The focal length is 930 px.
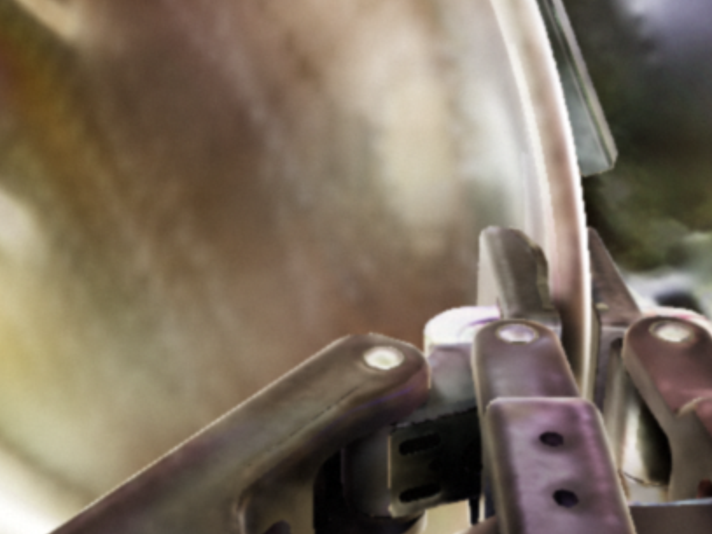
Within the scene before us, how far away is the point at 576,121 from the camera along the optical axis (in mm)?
214

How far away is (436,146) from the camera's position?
0.19 meters

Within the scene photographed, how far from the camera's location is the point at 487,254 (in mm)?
155

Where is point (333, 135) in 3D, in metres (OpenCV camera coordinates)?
(-0.005, -0.028, 0.197)

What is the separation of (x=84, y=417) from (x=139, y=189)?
0.08 meters

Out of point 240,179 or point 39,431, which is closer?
point 240,179

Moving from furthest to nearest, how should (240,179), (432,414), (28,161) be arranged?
(28,161)
(240,179)
(432,414)

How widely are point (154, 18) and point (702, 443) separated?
0.503 feet

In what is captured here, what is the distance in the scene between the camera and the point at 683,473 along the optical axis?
0.10 m

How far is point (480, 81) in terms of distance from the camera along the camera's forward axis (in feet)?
0.57

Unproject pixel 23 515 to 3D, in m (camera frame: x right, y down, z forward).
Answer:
(-0.098, 0.073, 0.281)

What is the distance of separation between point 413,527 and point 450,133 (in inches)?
3.43

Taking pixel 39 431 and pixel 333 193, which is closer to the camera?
pixel 333 193

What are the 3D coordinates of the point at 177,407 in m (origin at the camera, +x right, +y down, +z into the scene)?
(-0.047, 0.037, 0.250)

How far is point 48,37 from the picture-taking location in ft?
0.72

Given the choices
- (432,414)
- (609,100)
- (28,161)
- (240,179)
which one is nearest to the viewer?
(432,414)

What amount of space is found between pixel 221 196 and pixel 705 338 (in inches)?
4.94

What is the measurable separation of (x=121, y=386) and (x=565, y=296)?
159 mm

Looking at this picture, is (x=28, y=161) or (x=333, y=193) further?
(x=28, y=161)

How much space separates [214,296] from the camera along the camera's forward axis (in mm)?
229

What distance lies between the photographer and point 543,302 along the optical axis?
0.447 feet

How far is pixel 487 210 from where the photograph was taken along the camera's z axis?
18.6 cm

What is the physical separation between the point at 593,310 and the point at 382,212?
7.3 cm
